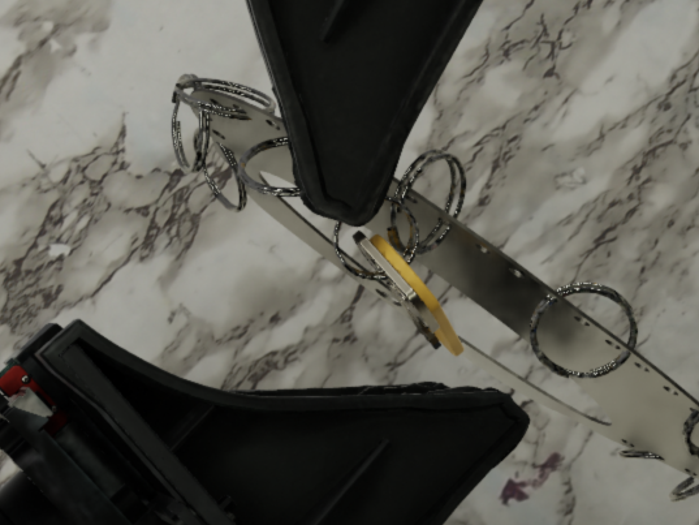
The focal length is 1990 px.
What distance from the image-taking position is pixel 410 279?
1.347ft

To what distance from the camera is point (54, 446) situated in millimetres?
474

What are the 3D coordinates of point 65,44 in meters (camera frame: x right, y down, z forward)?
(-0.111, -0.085, 0.776)

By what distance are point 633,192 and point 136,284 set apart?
184 millimetres

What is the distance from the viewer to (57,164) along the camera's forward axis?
0.76m

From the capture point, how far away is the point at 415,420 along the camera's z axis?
502 mm

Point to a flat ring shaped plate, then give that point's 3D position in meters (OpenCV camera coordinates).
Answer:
(672,433), at (0.079, 0.042, 0.489)

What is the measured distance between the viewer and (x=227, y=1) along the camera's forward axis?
76.7 centimetres

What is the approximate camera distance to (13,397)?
484mm

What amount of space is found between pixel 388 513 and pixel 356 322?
21.6 cm

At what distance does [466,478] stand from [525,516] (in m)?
0.18

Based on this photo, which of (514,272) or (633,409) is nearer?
(514,272)

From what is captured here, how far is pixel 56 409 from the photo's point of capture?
19.68 inches

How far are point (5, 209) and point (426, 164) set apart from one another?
372 mm

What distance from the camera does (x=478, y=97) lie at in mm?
731

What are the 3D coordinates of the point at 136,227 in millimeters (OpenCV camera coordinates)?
(-80, -13, 741)

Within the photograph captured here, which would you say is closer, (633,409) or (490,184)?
(633,409)

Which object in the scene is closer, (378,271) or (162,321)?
(378,271)
